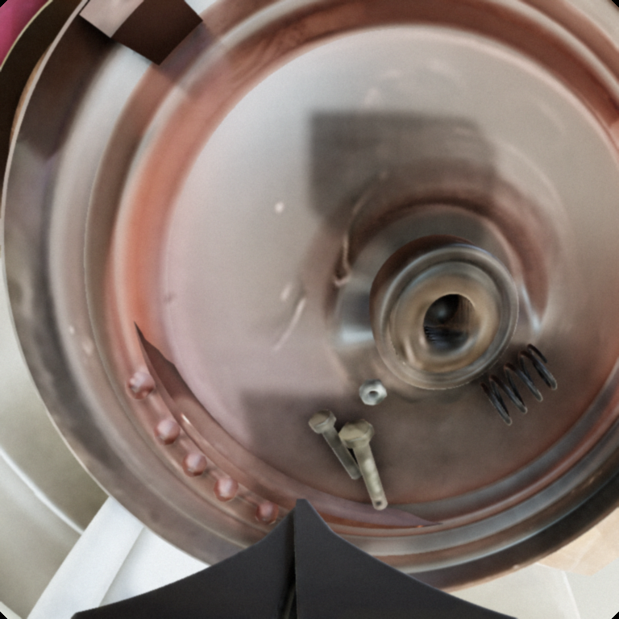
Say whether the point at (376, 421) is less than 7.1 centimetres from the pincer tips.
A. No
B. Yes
B
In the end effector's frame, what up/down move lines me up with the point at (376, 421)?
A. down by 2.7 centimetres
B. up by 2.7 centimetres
B
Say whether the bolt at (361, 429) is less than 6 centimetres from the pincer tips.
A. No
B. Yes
B
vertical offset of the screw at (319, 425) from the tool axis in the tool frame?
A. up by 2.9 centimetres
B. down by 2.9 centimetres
A
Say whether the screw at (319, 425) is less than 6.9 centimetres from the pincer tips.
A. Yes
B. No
A
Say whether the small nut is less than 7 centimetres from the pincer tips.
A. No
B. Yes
B
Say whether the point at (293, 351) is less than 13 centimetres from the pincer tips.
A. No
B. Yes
B
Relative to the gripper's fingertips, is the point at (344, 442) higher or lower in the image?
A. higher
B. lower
A
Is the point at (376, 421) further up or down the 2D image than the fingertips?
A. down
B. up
B
